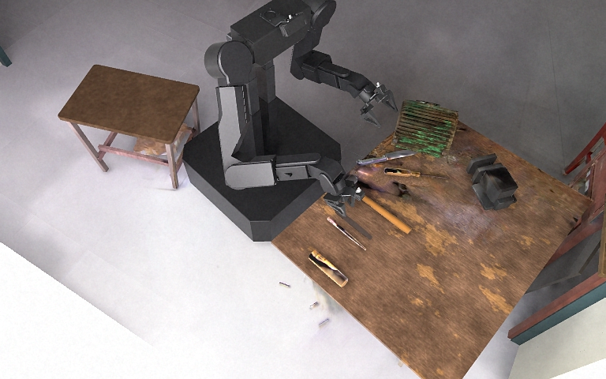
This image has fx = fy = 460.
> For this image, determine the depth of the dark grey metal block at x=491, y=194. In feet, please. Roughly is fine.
Approx. 5 ft
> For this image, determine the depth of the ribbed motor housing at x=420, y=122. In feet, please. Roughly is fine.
Approx. 5 ft
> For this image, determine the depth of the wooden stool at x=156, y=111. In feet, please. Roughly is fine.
Approx. 7 ft
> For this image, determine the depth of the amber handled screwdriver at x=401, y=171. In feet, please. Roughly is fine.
Approx. 6 ft
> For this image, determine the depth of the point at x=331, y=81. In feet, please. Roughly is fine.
Approx. 6 ft
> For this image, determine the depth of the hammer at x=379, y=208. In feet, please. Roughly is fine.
Approx. 5 ft
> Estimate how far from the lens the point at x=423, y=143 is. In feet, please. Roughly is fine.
Approx. 5 ft
